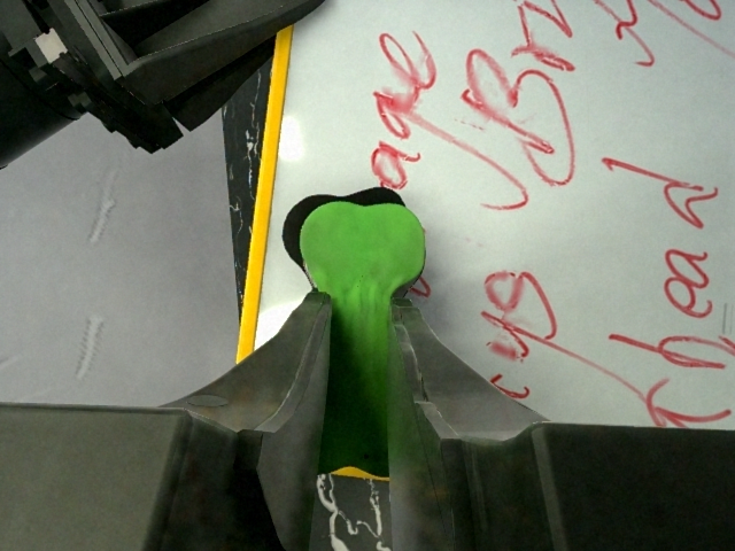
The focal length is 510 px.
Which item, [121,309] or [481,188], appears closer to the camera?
[481,188]

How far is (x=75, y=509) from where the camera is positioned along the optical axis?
3.1cm

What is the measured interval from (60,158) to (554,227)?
49.6 cm

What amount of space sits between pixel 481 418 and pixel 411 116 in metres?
0.142

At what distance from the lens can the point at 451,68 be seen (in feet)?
0.628

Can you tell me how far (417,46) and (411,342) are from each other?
0.132m

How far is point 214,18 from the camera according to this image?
18.8 cm

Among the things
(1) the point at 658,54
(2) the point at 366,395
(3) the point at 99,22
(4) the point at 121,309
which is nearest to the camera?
(2) the point at 366,395

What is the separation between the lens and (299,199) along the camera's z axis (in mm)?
190

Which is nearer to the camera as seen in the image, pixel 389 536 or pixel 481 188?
pixel 481 188

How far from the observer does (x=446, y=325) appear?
186 mm

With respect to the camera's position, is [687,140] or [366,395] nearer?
[366,395]

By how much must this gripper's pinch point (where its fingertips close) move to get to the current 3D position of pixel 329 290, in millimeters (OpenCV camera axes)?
(-9, 1, 3)

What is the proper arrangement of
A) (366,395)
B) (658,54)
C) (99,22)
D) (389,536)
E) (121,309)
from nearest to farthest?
(366,395)
(99,22)
(658,54)
(389,536)
(121,309)

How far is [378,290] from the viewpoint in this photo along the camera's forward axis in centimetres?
14.2

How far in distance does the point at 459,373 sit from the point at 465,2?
15.8 centimetres

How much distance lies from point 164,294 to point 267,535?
0.518 m

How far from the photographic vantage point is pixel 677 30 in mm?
190

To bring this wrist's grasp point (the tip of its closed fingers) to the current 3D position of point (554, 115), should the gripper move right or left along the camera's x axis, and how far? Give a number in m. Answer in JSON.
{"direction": "right", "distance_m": 0.071}

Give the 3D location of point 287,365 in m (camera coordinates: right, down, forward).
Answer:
(-0.015, 0.016, 0.094)

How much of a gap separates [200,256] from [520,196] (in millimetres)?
464

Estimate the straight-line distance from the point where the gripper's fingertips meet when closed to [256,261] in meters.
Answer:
0.061

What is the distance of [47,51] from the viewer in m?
0.154

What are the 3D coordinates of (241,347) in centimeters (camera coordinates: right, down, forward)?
(-4.5, 2.6, 18.5)

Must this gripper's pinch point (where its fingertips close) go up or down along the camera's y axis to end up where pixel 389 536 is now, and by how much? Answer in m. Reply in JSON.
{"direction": "down", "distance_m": 0.183}

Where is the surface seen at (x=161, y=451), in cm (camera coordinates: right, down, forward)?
(-1.3, 1.1, 3.3)

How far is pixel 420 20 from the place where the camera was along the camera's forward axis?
0.193 meters
